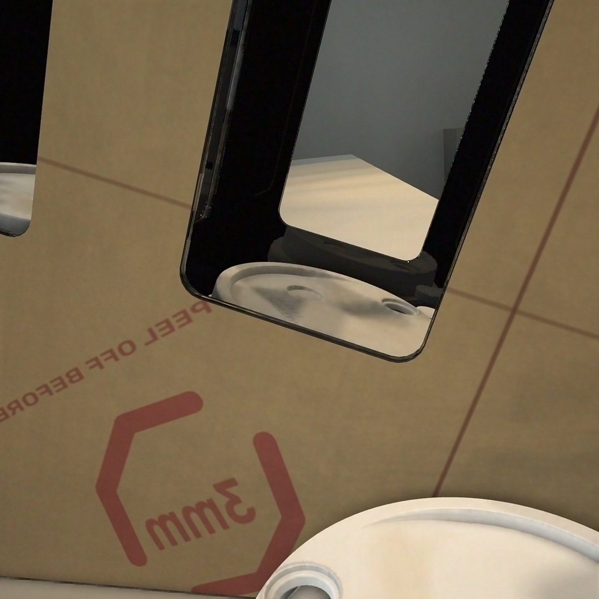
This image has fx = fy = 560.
> What's the camera's distance to pixel x=376, y=555? [centimeters]
10.8
> How much further from the camera does pixel x=192, y=240 appear to be than pixel x=564, y=15? [centimeters]
9.1
> So how far is pixel x=201, y=100 from pixel x=564, y=15? [centimeters]
7.4
> For this image, is the camera closer to pixel x=201, y=100 or not, when compared with pixel x=332, y=458?
yes
> Estimate the real-world distance between pixel x=376, y=555 and pixel x=318, y=381. [centimeters]
4.3
> distance camera pixel x=318, y=381
[centimeters]
13.8
